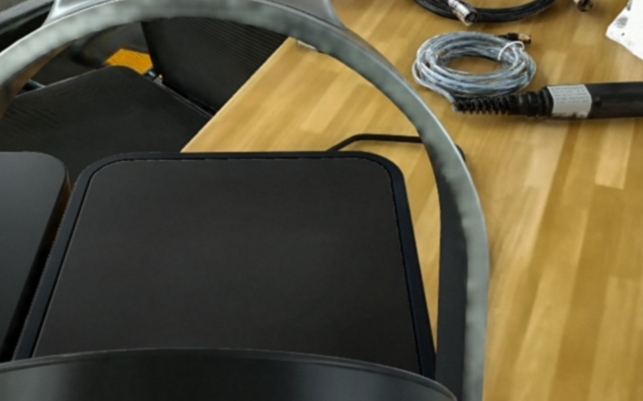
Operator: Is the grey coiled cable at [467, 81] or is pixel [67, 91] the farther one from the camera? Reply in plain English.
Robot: Given the grey coiled cable at [467, 81] and pixel [67, 91], the farther one from the lens is pixel [67, 91].
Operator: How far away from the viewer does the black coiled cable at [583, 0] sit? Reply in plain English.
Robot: The black coiled cable at [583, 0] lies at roughly 115.3 centimeters from the camera.
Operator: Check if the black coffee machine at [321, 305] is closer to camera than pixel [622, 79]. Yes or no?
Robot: Yes
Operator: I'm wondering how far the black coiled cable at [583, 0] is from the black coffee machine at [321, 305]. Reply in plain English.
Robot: Straight-line distance, the black coffee machine at [321, 305] to the black coiled cable at [583, 0]: 100.5 centimeters.
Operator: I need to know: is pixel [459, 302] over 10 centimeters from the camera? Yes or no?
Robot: Yes
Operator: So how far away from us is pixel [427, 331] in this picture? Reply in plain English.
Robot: The camera sees pixel [427, 331] at a depth of 25.5 centimeters.
